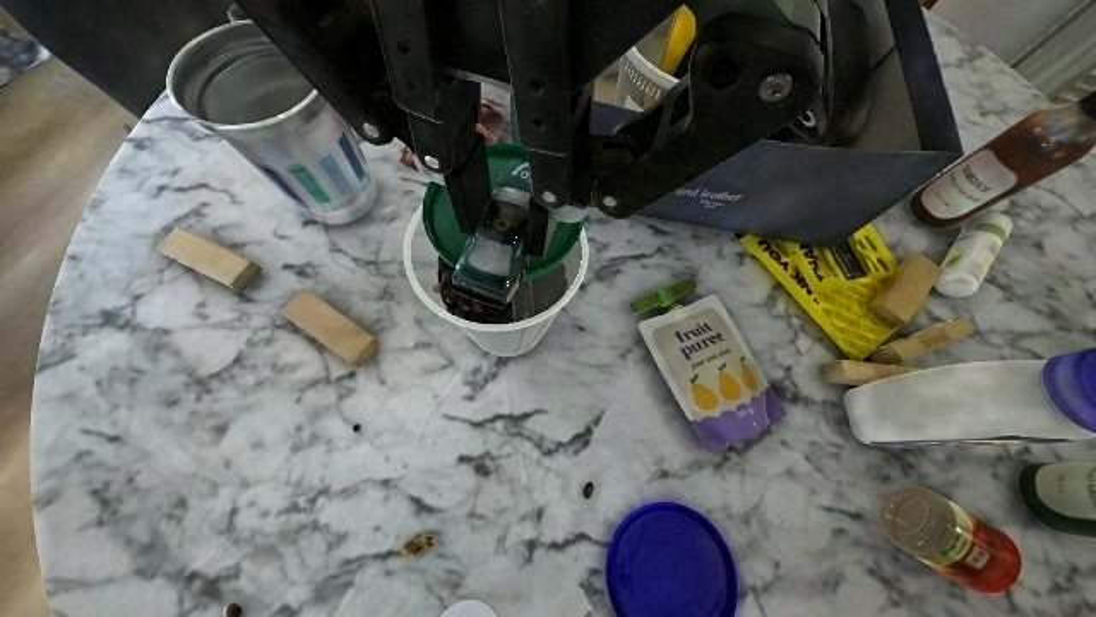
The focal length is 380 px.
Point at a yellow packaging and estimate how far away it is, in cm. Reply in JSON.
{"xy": [793, 278], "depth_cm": 33.9}
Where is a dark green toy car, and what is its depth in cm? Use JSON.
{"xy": [495, 278], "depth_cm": 14.6}
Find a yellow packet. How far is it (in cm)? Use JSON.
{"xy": [874, 268], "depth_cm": 35.2}
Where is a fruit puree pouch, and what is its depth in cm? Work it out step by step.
Position in the image: (696, 340)
Edges: (673, 304), (749, 436)
Size in pixels = √((749 - 673)² + (436 - 304)²) = 152 px
Actual size ≈ 11.1 cm
Distance from the camera = focal length × actual size / size in pixels = 380 × 11.1 / 152 = 27.8 cm
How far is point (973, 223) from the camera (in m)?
0.354
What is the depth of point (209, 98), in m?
0.257
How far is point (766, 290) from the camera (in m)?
0.340
